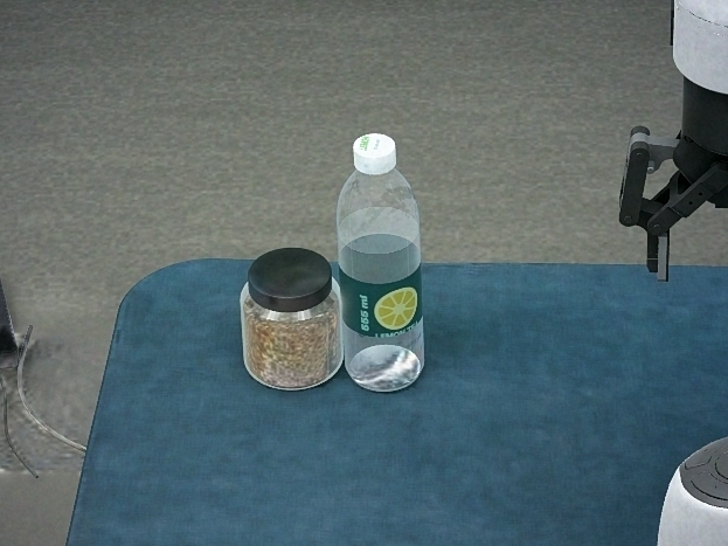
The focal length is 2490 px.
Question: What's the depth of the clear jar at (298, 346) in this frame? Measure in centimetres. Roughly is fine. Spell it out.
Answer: one hundred ninety-three centimetres

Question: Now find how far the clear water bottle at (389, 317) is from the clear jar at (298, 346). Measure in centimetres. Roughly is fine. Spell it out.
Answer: eight centimetres

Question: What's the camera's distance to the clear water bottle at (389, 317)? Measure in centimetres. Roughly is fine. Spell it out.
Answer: one hundred ninety-one centimetres

